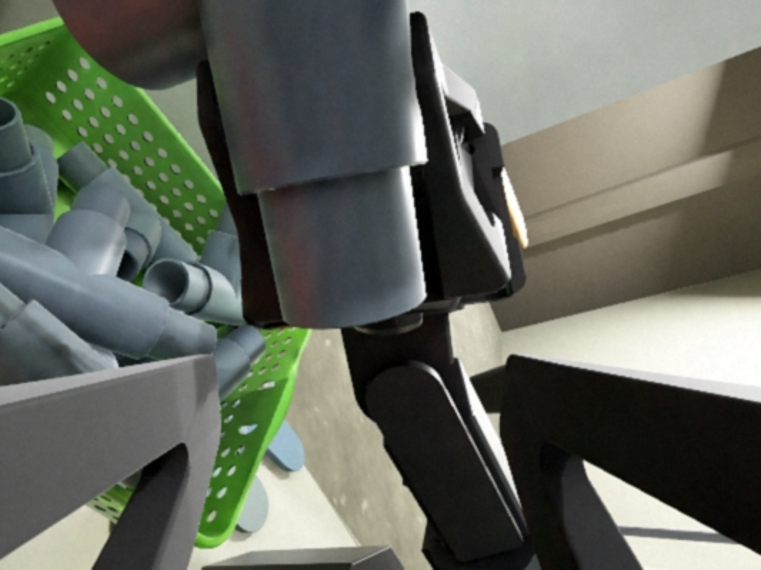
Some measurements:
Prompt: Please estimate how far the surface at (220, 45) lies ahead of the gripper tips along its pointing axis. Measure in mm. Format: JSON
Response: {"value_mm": 19}

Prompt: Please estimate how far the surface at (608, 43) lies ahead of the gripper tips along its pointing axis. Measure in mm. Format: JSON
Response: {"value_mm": 274}

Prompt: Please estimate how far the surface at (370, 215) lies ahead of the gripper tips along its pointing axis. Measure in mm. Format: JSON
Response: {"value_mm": 15}

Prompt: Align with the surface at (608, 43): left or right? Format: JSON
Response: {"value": "right"}

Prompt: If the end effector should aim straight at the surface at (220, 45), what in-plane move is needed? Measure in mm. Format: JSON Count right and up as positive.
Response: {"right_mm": -23, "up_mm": 54}

